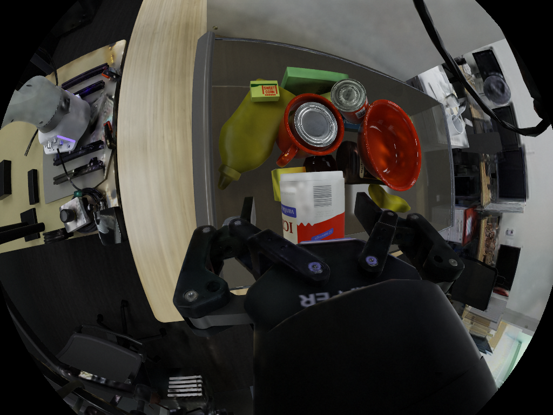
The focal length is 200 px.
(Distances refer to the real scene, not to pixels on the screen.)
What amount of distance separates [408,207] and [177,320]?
52.3 cm

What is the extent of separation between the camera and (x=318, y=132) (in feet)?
0.835

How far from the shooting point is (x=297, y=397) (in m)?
0.027

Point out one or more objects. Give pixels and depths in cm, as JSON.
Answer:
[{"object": "emergency stop box", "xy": [73, 209], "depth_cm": 32.1}, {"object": "red can", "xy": [353, 93], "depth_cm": 23.6}, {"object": "red bowl", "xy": [383, 119], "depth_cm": 30.9}]

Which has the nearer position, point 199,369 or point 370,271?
point 370,271

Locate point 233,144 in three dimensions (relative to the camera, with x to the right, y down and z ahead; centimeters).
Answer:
(-5.8, -8.6, 25.6)

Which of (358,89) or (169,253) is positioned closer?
(358,89)

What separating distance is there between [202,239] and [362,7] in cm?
34.2

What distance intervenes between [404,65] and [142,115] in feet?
1.521

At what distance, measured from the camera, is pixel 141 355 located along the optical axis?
732 mm

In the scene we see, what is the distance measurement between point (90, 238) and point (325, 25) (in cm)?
175.1

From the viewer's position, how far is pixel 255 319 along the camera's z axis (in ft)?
0.210

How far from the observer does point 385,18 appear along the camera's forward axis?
0.520 feet

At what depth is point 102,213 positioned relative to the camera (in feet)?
0.788

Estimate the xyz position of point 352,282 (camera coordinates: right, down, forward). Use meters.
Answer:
(0.031, 0.031, 0.074)

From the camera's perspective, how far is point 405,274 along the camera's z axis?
0.073 meters

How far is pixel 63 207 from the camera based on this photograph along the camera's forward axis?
0.998 feet

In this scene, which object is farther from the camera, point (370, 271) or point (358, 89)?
point (358, 89)
